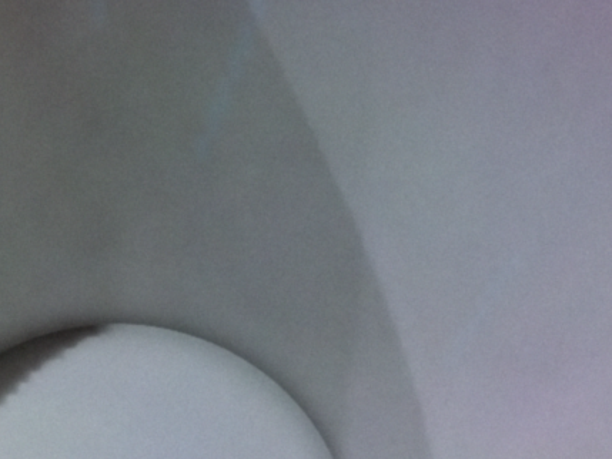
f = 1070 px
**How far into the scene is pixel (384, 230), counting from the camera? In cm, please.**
approximately 13 cm

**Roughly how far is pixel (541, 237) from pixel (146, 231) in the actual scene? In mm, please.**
approximately 58 mm

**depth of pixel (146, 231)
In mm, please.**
approximately 145 mm

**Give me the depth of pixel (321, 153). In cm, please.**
approximately 13 cm

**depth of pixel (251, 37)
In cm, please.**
approximately 12 cm

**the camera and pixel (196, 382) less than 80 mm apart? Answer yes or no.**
no

